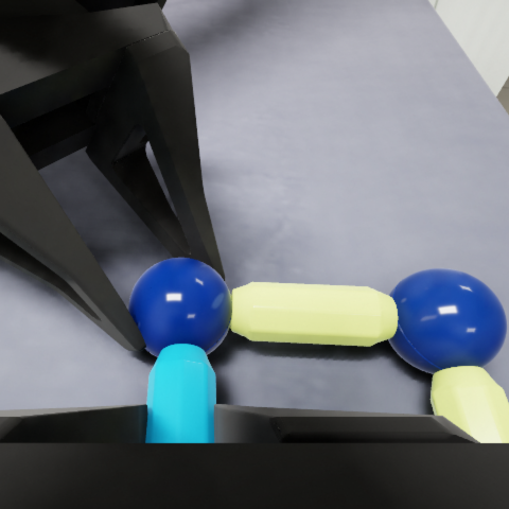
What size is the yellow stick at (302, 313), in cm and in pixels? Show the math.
Actual span ≈ 5.1 cm
Edges: (232, 310), (397, 317)
Apparent span = √((397 - 232)² + (317 - 310)²) = 165 px
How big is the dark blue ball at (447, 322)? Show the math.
Actual span ≈ 3.0 cm
Edges: (447, 268), (447, 368)
Apparent span = 368 - 268 = 100 px
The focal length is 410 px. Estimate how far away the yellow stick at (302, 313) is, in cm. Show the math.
Depth = focal length · actual span / apparent span = 410 · 5.1 / 165 = 12.7 cm
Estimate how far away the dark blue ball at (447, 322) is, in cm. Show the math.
Depth = focal length · actual span / apparent span = 410 · 3.0 / 100 = 12.3 cm
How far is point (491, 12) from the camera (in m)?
0.499
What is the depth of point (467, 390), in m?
0.112
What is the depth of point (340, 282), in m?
0.163
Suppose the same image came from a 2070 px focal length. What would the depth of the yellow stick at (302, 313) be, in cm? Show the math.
Depth = focal length · actual span / apparent span = 2070 · 5.1 / 165 = 64.0 cm
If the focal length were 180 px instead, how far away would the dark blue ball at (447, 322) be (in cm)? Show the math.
Depth = focal length · actual span / apparent span = 180 · 3.0 / 100 = 5.4 cm
